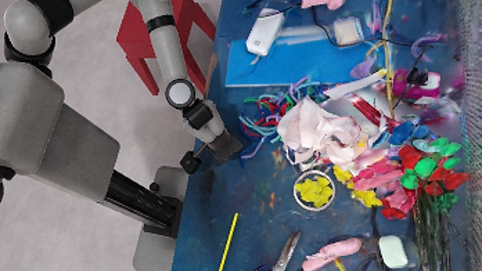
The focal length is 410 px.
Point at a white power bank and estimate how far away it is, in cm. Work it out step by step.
Position in the image: (263, 39)
Opposite edges: (253, 26), (278, 37)
Span in pixels = sqrt((278 - 253)^2 + (37 - 26)^2) = 27 px
True span: about 7.5 cm
Depth = focal length * true span / span in pixels = 410 * 7.5 / 27 = 113.9 cm
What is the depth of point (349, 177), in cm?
91.7
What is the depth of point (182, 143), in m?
2.118
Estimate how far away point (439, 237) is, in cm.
79.1
